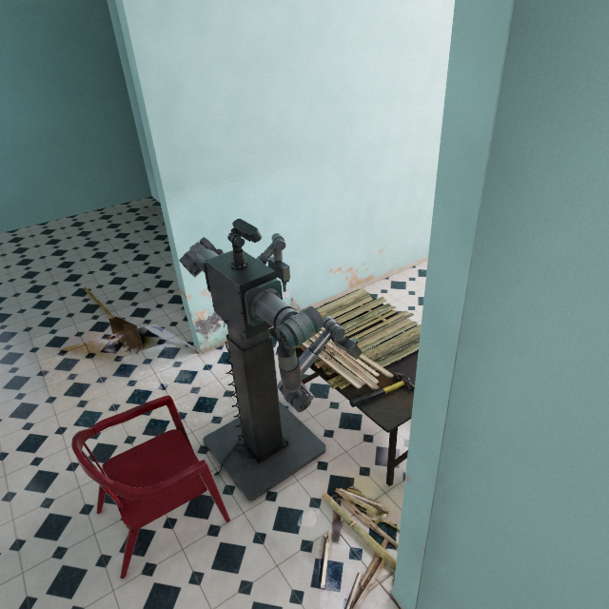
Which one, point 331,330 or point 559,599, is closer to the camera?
point 559,599

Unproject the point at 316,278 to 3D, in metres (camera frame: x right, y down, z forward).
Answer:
(0.088, -0.193, 3.584)

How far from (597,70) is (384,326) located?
6.202ft

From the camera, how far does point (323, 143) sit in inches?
122.00

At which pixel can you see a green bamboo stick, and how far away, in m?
[350, 521], 2.175 m

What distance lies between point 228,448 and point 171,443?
36.4 centimetres

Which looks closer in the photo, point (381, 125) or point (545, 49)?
point (545, 49)

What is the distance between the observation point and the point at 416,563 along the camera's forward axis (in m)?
1.69

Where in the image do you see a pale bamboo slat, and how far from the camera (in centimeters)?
(377, 387), 215.1 centimeters

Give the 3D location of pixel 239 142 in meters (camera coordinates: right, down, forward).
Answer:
(-0.372, -0.926, 2.776)

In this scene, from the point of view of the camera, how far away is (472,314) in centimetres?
106.5

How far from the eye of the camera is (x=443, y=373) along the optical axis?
1208 millimetres

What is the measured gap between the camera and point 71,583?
202.4 centimetres

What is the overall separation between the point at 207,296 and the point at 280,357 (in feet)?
4.78

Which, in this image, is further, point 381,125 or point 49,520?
point 381,125

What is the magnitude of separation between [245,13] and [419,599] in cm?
275.5

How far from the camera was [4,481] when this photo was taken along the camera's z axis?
2.47 metres

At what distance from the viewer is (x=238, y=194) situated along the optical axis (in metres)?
2.92

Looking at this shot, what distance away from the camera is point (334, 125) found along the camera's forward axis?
308.7cm

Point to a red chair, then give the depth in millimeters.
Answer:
(166, 461), 2186 millimeters

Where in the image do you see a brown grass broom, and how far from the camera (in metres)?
(127, 332), 3.481 metres
